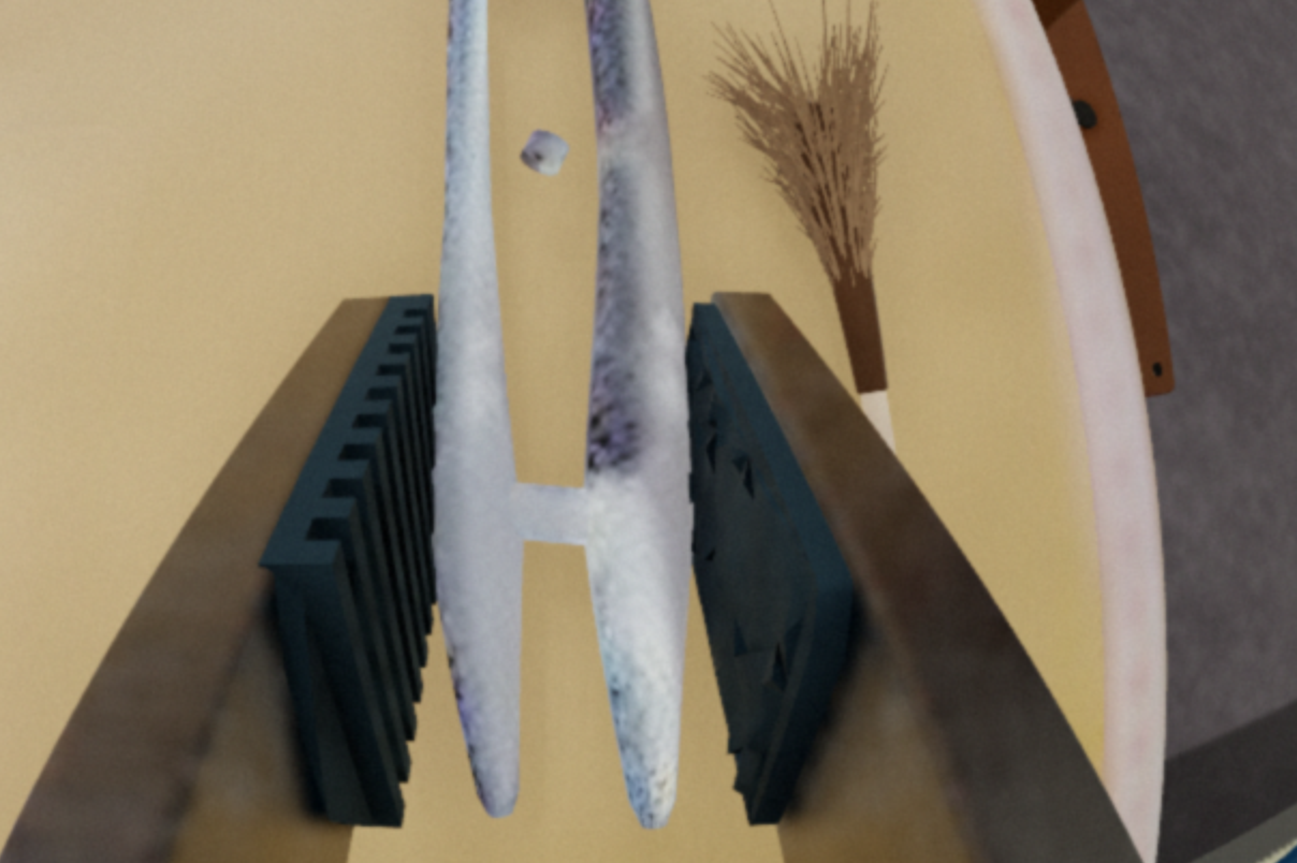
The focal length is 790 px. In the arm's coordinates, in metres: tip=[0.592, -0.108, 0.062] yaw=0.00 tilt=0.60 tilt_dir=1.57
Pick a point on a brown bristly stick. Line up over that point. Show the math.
Brown bristly stick: at (838, 226)
Going straight down, the gripper lands at: (557, 418)
Error right in the picture ≈ 0.031 m
Error up in the picture ≈ 0.021 m
Picture right, in the arm's axes = (cos(yaw), sin(yaw)) = (cos(0.00), sin(0.00)) = (1.000, 0.000)
Picture up, in the arm's axes = (-sin(yaw), cos(yaw)) = (0.000, 1.000)
Move = error right × picture right + error up × picture up = 0.031 × (1.000, 0.000) + 0.021 × (0.000, 1.000) = (0.031, 0.021) m
Goal = tip + move = (0.592, -0.108) + (0.031, 0.021) = (0.623, -0.087) m
Length of the move = √(0.031² + 0.021²) = 0.037 m
Lined up before moving (within 0.02 m)? 0.037 ≥ 0.02, so no
